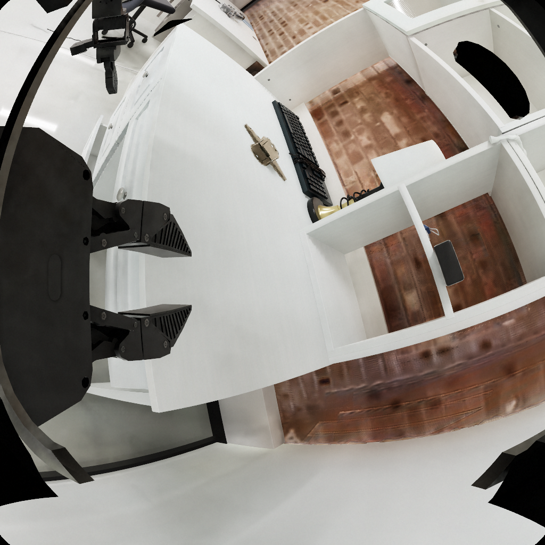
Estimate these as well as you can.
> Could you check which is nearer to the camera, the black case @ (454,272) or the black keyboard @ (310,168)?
the black case
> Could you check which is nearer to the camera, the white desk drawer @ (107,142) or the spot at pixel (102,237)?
the spot at pixel (102,237)
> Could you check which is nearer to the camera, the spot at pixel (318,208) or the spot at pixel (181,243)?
the spot at pixel (181,243)
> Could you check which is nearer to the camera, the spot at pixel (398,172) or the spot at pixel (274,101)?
the spot at pixel (398,172)
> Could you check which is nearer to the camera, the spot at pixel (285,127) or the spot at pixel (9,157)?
the spot at pixel (9,157)
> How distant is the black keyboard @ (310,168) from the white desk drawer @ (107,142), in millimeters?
658 millimeters
